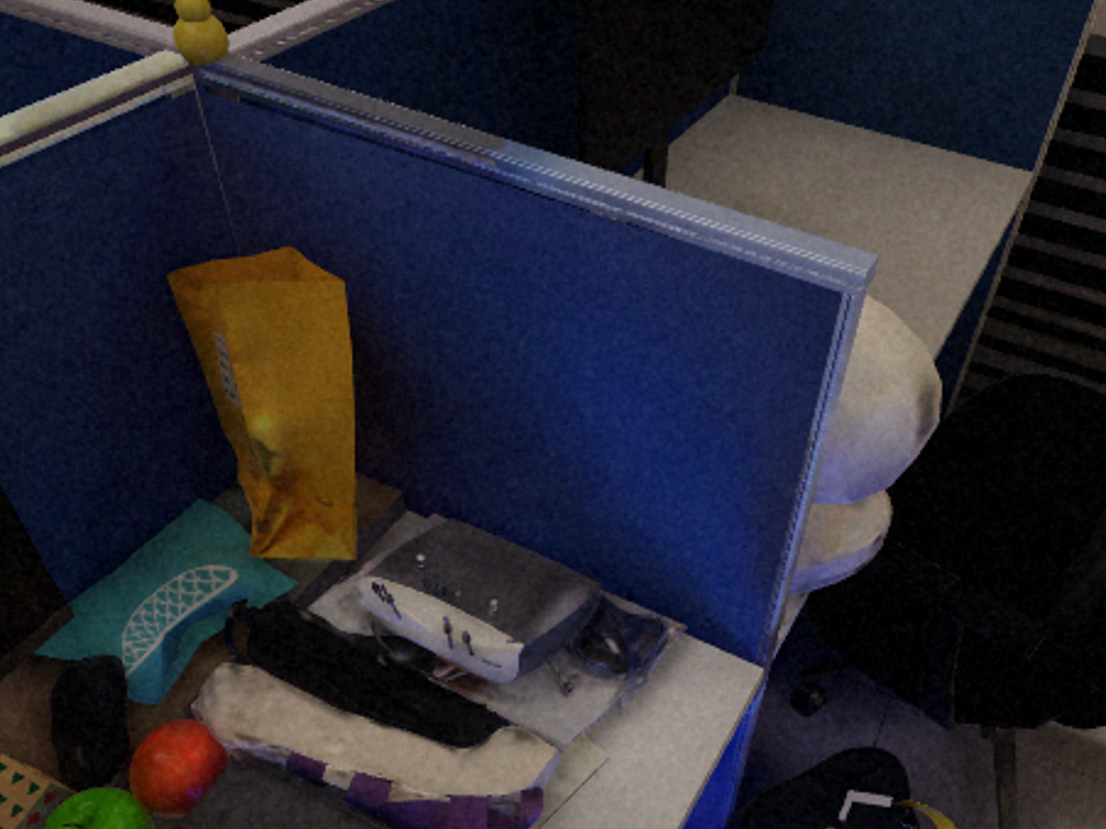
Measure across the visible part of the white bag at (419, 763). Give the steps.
Physical size ≈ 32.2 cm
Edges: (218, 665), (535, 820)
Apparent size = √((535 - 218)² + (820 - 665)²) = 353 px
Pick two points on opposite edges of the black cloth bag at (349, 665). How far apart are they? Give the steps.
Physical size ≈ 27.2 cm
Edges: (225, 624), (503, 717)
Apparent size = √((503 - 225)² + (717 - 624)²) = 293 px
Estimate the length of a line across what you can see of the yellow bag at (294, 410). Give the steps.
Physical size ≈ 29.8 cm
Edges: (248, 257), (339, 559)
Apparent size = √((339 - 248)² + (559 - 257)²) = 315 px
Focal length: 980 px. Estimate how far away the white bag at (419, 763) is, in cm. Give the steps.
Distance = focal length × physical size / apparent size = 980 × 32.2 / 353 = 89.4 cm
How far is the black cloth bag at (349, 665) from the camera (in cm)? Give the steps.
Distance = focal length × physical size / apparent size = 980 × 27.2 / 293 = 91.0 cm
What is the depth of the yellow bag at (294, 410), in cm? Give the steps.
Distance = focal length × physical size / apparent size = 980 × 29.8 / 315 = 92.7 cm
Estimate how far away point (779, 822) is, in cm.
122.7
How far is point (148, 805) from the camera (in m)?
0.803
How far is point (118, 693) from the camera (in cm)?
85.1
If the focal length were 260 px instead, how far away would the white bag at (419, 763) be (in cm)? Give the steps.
Distance = focal length × physical size / apparent size = 260 × 32.2 / 353 = 23.7 cm
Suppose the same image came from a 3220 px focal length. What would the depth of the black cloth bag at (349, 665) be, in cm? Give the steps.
Distance = focal length × physical size / apparent size = 3220 × 27.2 / 293 = 298.9 cm
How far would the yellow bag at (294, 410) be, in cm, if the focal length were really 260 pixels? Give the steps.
Distance = focal length × physical size / apparent size = 260 × 29.8 / 315 = 24.6 cm
